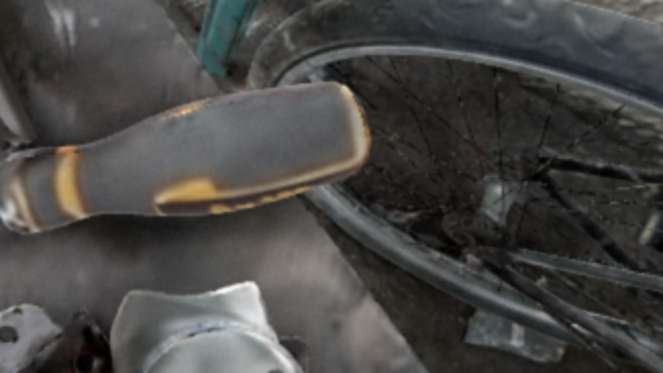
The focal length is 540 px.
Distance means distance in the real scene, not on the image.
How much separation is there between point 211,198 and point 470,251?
1.816 feet

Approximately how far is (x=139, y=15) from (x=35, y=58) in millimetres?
39

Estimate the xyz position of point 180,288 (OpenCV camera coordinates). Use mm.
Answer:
(-52, 33, 179)

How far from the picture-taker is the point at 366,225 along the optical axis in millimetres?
941

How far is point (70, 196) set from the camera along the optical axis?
146 mm

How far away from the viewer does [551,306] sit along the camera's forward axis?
2.360ft

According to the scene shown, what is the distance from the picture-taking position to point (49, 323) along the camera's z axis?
0.478 ft

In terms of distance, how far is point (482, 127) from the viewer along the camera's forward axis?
40.82 inches

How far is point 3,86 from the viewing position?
0.152 meters

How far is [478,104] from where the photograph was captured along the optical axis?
1035 mm

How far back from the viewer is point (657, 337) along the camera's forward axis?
69.9cm

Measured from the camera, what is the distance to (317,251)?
18.9 cm

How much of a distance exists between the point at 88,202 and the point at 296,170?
0.061m

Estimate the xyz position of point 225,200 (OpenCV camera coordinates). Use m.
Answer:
(-0.031, 0.003, 0.151)

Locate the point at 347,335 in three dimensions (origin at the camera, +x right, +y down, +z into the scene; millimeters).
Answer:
(2, 47, 192)

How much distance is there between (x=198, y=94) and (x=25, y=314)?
86mm

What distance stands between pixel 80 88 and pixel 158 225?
0.177 ft
